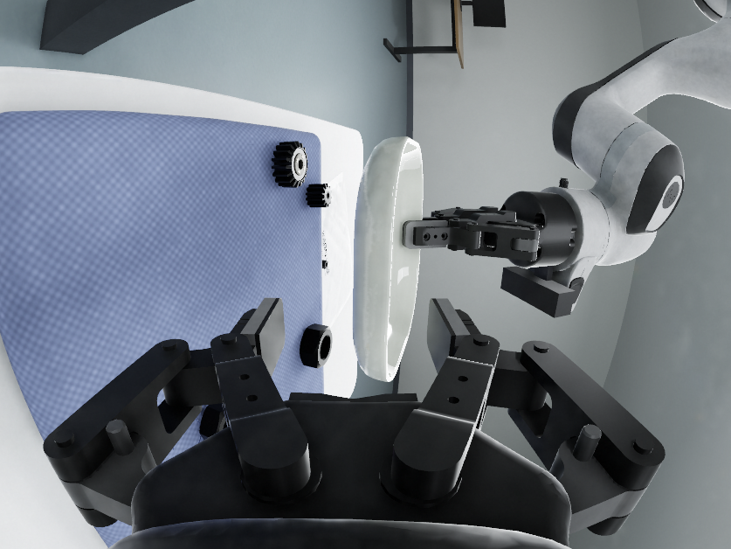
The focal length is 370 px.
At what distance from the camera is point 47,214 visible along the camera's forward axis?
153 millimetres

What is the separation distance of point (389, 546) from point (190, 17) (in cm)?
147.1

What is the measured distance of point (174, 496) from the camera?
5.1 centimetres

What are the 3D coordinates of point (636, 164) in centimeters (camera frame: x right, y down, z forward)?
(26.7, -10.6, 28.8)

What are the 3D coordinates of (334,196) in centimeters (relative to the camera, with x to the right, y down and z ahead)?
(-5.2, -13.2, 61.7)

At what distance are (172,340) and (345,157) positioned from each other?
59.7 cm

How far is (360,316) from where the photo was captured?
0.182 m

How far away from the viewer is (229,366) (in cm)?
8.5

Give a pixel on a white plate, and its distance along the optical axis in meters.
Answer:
(390, 177), 0.166 meters

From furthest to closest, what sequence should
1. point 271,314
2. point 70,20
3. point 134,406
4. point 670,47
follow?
point 70,20 → point 670,47 → point 271,314 → point 134,406

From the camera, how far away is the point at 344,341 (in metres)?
0.763

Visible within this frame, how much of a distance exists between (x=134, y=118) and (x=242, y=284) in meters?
0.194

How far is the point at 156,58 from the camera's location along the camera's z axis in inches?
35.81

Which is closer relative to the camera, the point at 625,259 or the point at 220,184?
the point at 220,184

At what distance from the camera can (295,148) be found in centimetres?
37.8

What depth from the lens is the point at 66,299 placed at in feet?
0.562

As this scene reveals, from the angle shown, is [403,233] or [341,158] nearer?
[403,233]

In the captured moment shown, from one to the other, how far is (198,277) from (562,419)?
28.5 cm
